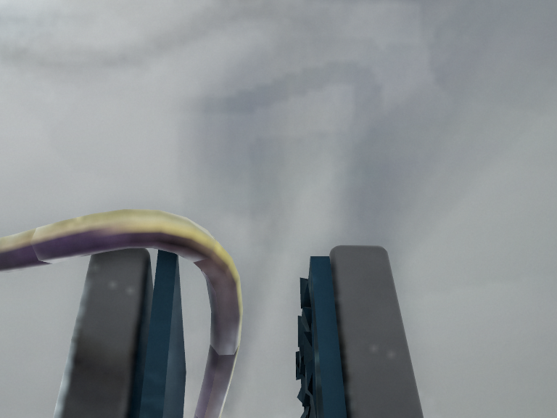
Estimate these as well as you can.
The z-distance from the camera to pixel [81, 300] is 85 millimeters.
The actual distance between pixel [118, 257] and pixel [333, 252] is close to 22 millimeters.
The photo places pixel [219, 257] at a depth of 82 millimeters.
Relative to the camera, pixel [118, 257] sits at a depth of 89 millimeters.
